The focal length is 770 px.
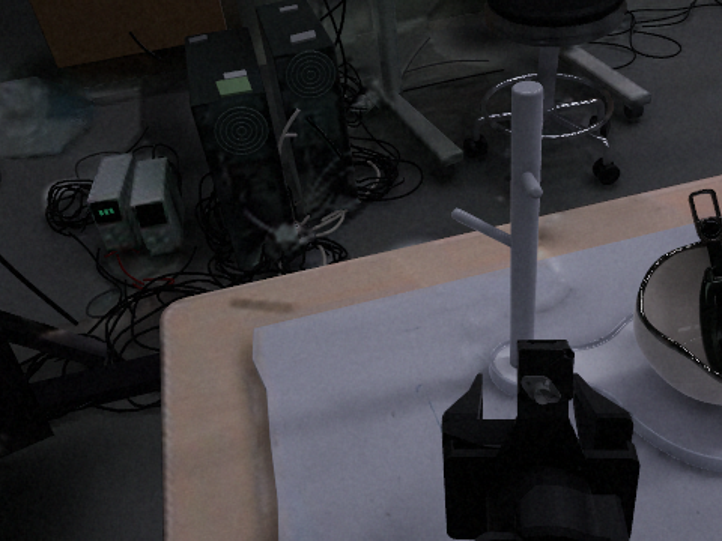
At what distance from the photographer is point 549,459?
1.281ft

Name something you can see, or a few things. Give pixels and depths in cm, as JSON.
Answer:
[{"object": "power supply", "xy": [157, 184], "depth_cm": 199.2}, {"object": "stool", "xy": [533, 17], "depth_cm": 167.3}, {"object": "computer", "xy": [242, 197], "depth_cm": 182.7}]

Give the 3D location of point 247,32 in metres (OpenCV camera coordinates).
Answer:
(-0.283, -0.596, 1.928)

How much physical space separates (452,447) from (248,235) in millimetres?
1535

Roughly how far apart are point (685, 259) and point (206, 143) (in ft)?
4.283

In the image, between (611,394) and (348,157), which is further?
(348,157)

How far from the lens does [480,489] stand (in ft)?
1.352

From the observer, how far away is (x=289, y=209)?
1876mm

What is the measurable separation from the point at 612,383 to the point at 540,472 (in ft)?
0.746

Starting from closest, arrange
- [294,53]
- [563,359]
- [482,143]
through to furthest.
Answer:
[563,359]
[294,53]
[482,143]

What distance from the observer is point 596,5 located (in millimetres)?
1672

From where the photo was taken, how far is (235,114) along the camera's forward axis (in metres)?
1.686

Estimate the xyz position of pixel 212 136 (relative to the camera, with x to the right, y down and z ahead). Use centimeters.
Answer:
(-32.8, -29.8, 171.2)

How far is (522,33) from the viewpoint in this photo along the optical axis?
5.583ft

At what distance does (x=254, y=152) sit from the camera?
5.770 ft

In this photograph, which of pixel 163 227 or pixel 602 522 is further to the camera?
pixel 163 227

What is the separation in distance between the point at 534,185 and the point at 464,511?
193 mm

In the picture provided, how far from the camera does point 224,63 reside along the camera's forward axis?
5.913 ft
